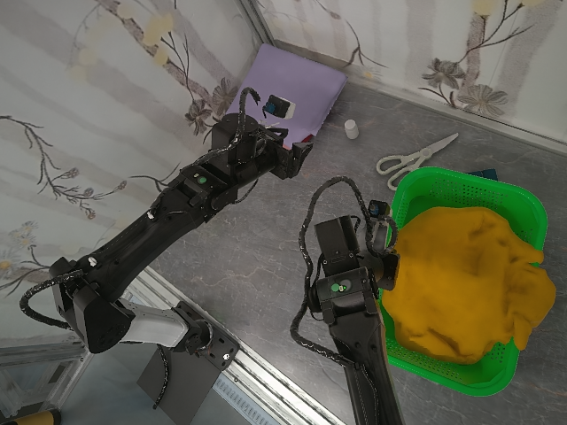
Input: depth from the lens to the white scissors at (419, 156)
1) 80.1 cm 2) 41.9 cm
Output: 1
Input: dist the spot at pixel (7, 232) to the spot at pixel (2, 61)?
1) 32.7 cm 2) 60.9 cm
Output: 1
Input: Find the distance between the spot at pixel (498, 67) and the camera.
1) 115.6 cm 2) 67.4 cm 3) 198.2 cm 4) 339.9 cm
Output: 2
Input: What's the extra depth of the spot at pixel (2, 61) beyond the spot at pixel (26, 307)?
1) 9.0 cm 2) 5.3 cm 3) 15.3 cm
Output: 1
